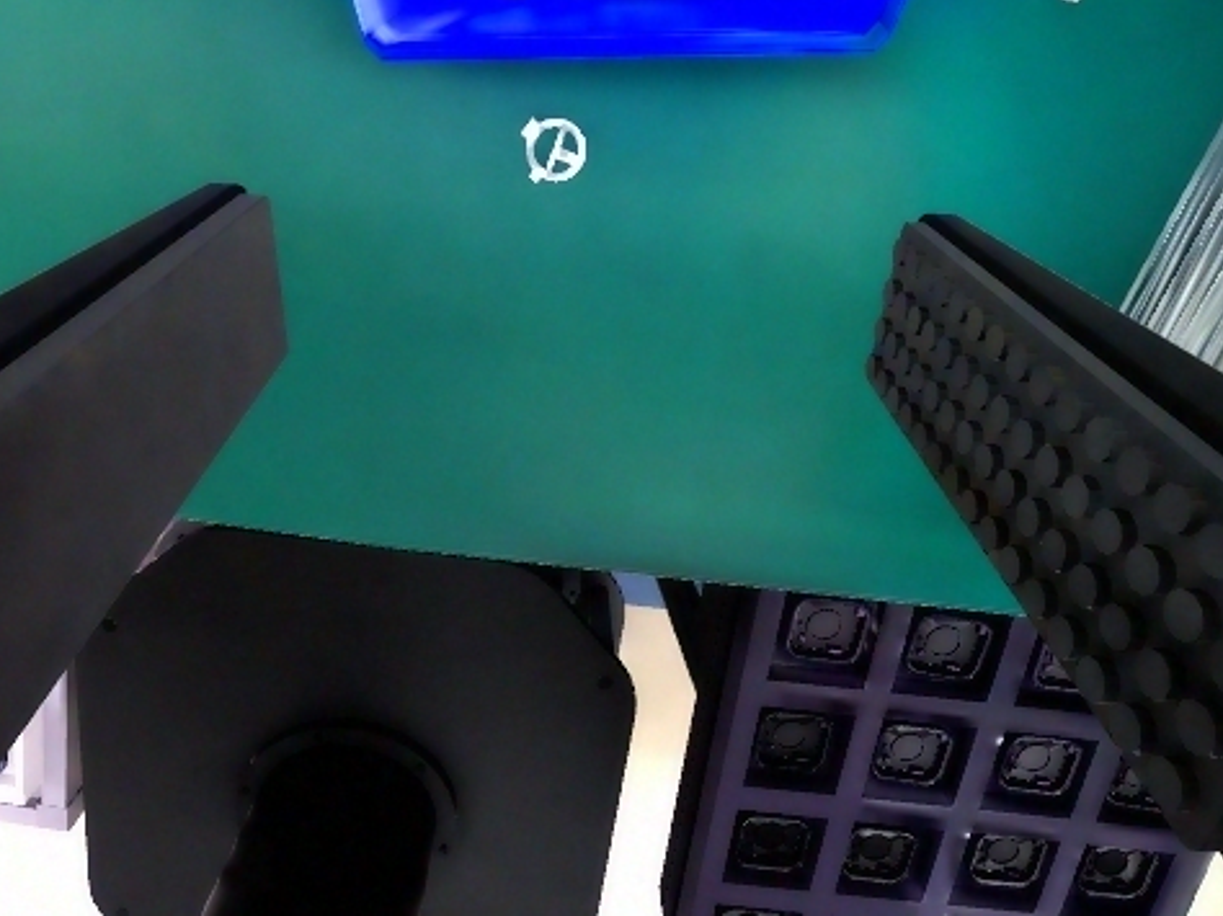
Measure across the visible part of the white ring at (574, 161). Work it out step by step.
Real span ≈ 1.7 cm
Opposite edges: (551, 118), (557, 180)
Apparent span = √((557 − 551)² + (180 − 118)²) = 62 px
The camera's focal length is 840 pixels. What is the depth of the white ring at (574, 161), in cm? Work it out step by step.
Depth = focal length × real span ÷ apparent span = 840 × 1.7 ÷ 62 = 23.0 cm
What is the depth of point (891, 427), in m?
0.258
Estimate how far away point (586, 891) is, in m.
0.760
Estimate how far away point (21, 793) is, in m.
0.747
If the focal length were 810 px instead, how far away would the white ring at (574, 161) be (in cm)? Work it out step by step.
Depth = focal length × real span ÷ apparent span = 810 × 1.7 ÷ 62 = 22.2 cm
